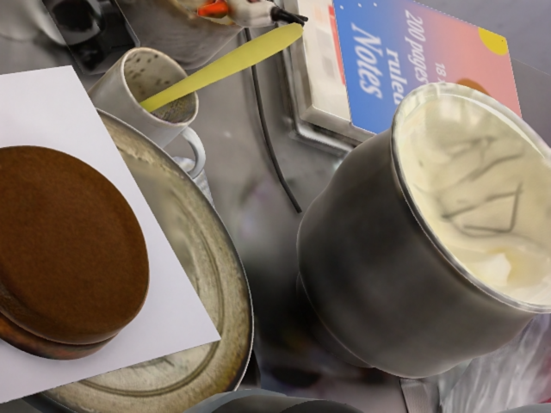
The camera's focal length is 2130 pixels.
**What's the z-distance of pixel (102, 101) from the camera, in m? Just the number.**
1.79

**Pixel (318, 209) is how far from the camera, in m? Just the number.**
1.84

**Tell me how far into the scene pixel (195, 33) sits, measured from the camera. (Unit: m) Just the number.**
1.92

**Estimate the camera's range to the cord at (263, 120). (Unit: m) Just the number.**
1.99

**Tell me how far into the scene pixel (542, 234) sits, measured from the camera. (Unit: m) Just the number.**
1.89

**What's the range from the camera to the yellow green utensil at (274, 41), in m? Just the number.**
1.81

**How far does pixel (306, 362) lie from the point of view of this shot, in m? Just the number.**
1.86

